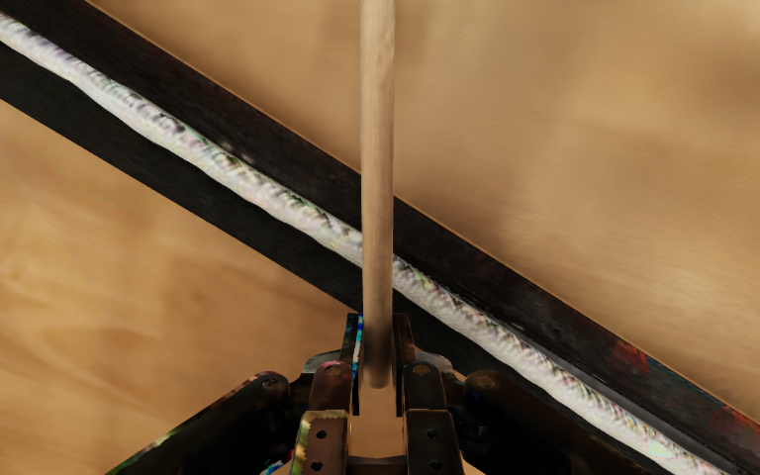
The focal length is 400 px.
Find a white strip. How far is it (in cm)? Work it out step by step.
Position in the image: (251, 191)
Endpoints: (173, 152), (189, 125)
Apparent span = √((189 − 173)² + (152 − 125)²) = 31 px
Physical span ≈ 1.6 cm
Depth = focal length × physical span ÷ apparent span = 400 × 1.6 ÷ 31 = 20.6 cm
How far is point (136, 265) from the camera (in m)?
0.29
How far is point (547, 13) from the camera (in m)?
0.22
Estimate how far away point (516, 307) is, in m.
0.21
